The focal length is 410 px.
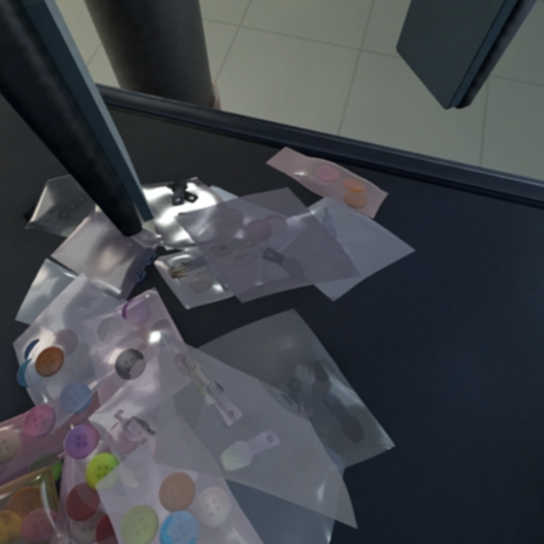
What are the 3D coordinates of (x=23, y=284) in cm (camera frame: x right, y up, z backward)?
(-14.4, -0.7, -23.5)

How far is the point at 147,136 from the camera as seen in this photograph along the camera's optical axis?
278mm

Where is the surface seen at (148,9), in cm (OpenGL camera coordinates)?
(-15.7, 33.5, -52.0)

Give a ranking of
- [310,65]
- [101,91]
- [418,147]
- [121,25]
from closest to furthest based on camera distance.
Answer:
[101,91] < [121,25] < [418,147] < [310,65]

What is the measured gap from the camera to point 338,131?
5.713ft

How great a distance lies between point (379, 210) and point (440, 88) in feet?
0.559

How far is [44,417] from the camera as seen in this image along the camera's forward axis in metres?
0.195

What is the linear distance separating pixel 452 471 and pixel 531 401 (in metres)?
0.057

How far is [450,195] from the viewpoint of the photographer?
0.261 meters

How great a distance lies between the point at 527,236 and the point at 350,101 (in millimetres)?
1734

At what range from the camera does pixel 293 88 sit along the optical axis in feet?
6.020

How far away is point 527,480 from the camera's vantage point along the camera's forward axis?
7.80 inches

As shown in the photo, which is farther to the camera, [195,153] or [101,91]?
[101,91]

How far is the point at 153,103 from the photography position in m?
0.290

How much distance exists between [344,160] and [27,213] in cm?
20.3

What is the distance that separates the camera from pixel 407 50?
9.4 cm

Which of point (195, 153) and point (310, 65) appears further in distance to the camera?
point (310, 65)
